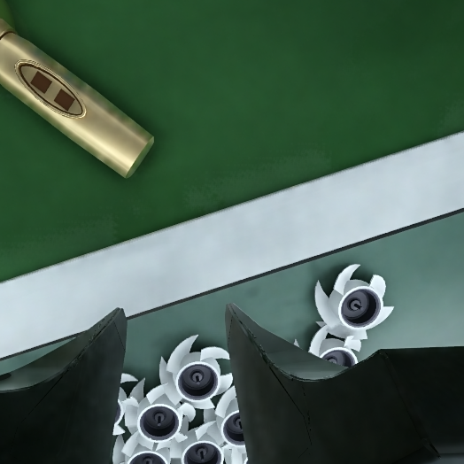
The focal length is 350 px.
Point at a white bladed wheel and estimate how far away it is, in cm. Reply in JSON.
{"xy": [202, 370], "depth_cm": 20.2}
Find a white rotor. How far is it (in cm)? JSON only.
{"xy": [162, 418], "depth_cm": 20.5}
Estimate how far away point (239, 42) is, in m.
0.18
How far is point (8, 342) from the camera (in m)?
0.20
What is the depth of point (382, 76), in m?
0.19
